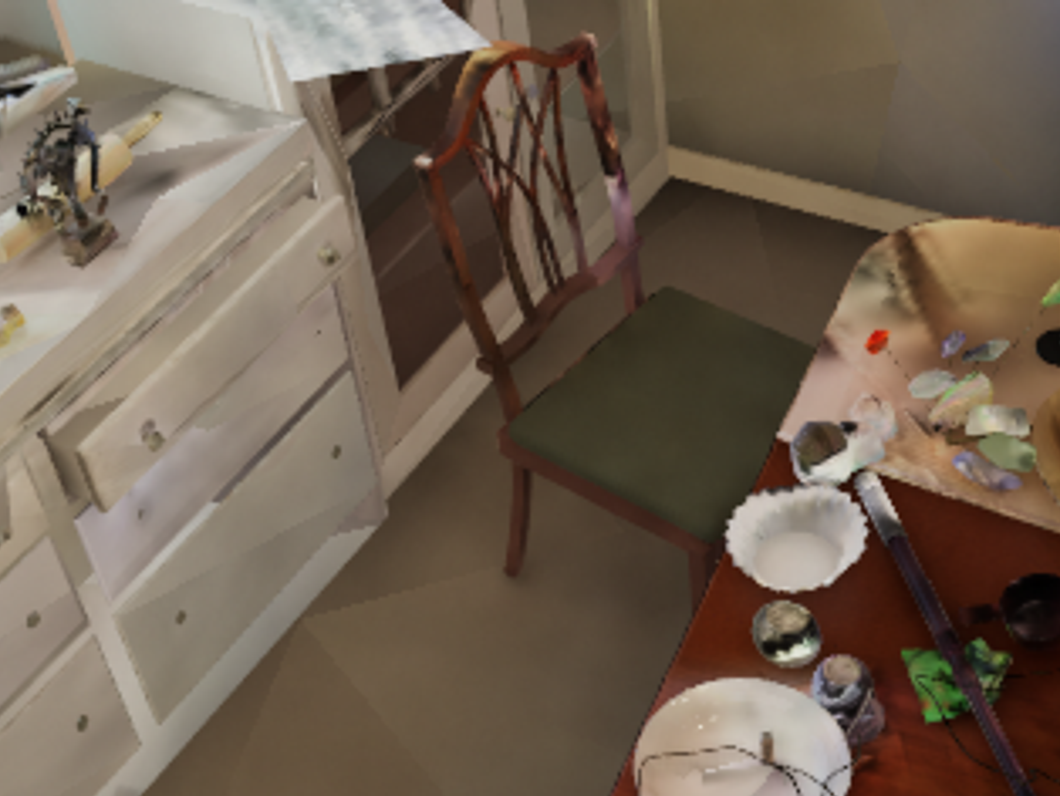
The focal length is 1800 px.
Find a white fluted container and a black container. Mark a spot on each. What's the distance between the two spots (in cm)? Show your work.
White fluted container: at (761, 537), depth ≈ 212.0 cm
Black container: at (1038, 602), depth ≈ 199.0 cm
Difference in the image plane ≈ 28.9 cm
Depth difference = 212.0 − 199.0 = 13.0 cm
Distance = √(difference in the image plane² + depth difference²) = √(28.9² + 13.0²) = 31.7 cm
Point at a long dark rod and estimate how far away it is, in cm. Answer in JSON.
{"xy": [1024, 794], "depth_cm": 179.9}
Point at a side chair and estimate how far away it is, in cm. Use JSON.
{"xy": [724, 379], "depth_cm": 281.8}
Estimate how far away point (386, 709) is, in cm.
303.8
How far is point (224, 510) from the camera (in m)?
2.906
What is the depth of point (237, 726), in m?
3.060
